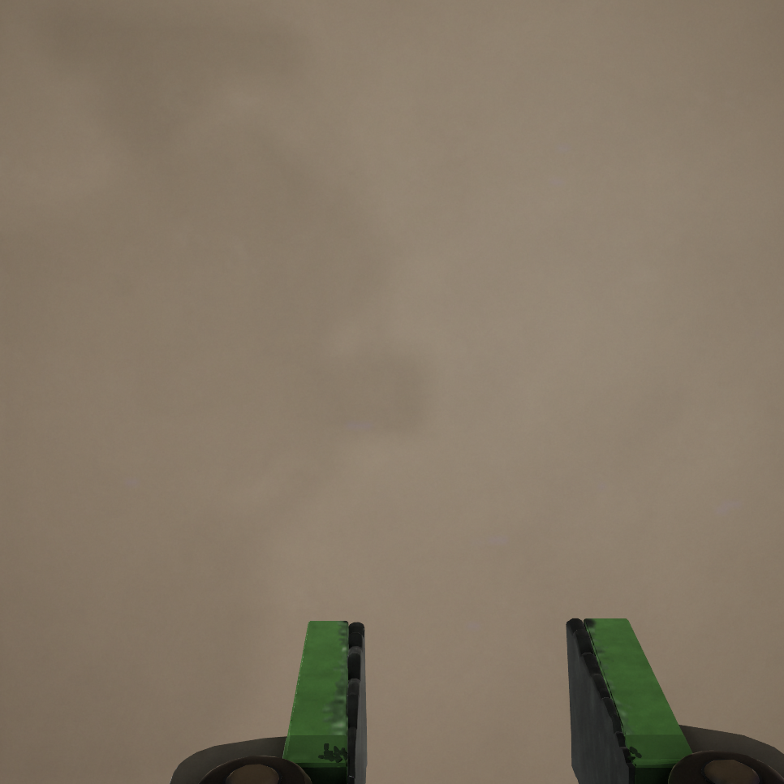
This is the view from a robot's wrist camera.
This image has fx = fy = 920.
How much distance separates the camera from pixel (460, 420)? Give it in metres. Reply in plain English. Answer: 0.33 meters from the camera.
How much distance separates the camera from pixel (529, 644)? Give it in metres. Reply in plain English. Answer: 0.34 meters from the camera.
How much distance separates the camera from pixel (421, 747)? Give it in metres. Reply in plain English. Answer: 0.35 meters from the camera.
The gripper must shift which way to line up with pixel (529, 644), left or right? Reply in plain English. Answer: Right, I think.
What's the planar correction from the current tool axis to pixel (421, 747)? Give it in metres. Reply in plain English. Answer: Move 0.01 meters left and 0.12 meters down.
